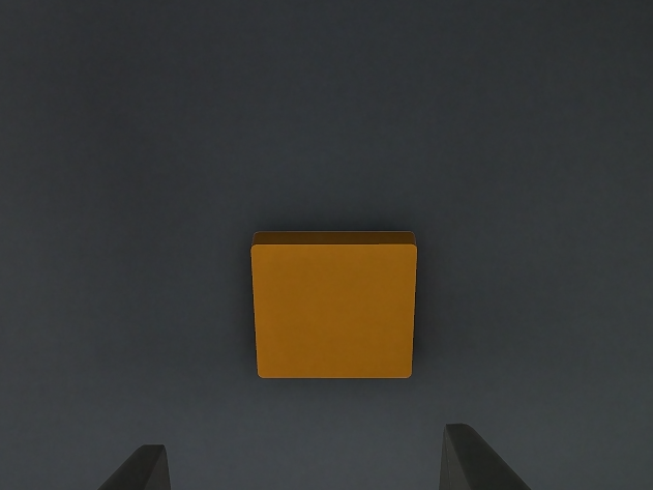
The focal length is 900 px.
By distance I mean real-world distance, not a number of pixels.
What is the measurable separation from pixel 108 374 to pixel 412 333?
52mm

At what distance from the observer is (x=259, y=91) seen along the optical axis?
127 millimetres

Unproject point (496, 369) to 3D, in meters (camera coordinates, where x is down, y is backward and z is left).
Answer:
(0.021, -0.150, -0.028)

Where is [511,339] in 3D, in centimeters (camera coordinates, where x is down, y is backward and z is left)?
(1.5, -14.7, -3.0)

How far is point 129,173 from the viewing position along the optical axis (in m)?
0.133

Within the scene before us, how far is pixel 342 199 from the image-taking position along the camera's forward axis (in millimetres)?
135

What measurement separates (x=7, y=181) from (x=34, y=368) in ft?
0.113

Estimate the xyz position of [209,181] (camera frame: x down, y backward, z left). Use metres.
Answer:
(-0.009, -0.134, 0.017)

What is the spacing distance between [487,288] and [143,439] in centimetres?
6.6

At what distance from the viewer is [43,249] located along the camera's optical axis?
140 mm

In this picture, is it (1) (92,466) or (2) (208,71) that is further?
(1) (92,466)

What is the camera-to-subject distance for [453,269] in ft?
0.463

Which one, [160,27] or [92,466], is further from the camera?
[92,466]

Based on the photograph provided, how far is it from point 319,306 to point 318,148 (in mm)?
25

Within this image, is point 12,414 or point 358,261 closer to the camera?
point 358,261

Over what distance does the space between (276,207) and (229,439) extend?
1.83 inches

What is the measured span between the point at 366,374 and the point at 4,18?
0.076 metres

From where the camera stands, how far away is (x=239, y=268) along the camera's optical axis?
0.141 meters

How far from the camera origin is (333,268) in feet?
0.445

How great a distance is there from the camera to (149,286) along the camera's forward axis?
0.143 m

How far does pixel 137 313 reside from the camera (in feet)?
0.477
